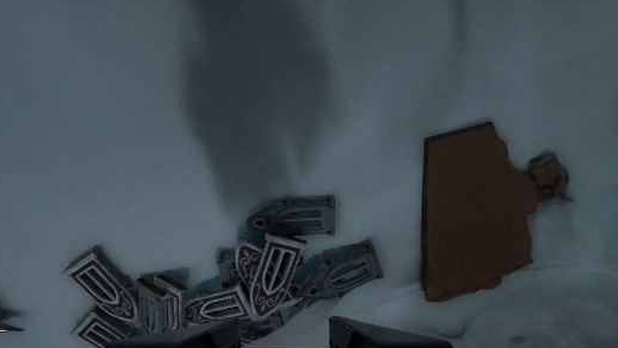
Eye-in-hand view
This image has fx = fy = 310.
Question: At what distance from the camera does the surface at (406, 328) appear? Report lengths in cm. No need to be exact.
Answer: approx. 32cm

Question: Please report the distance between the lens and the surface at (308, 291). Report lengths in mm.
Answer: approx. 270mm

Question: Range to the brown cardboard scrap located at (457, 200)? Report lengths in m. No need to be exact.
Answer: approx. 0.28m

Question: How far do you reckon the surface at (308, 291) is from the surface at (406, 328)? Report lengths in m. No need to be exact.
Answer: approx. 0.12m

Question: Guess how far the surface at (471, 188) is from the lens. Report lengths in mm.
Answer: approx. 278mm

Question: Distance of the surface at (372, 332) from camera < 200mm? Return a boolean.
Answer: true

